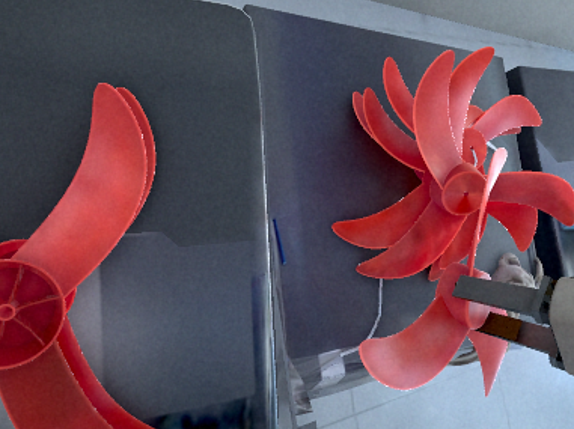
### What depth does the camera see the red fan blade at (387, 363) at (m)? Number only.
0.384

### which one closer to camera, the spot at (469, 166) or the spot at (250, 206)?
spot at (250, 206)

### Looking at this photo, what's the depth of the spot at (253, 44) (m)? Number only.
0.482

